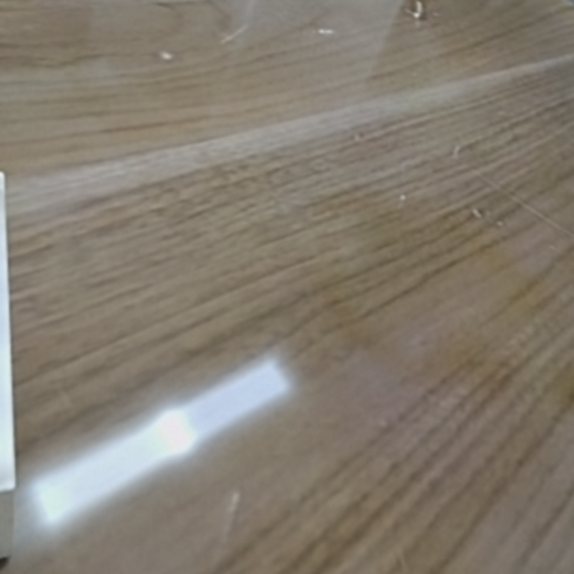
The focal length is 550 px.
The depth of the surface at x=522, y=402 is 0.180 m.
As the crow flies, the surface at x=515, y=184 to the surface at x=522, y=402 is 0.108 m.
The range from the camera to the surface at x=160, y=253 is 0.156 m.
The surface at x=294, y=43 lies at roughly 0.244 m from the camera.
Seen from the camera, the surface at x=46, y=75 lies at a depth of 0.175 m.
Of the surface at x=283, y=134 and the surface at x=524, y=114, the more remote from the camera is the surface at x=524, y=114.
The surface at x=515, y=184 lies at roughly 0.247 m from the camera.
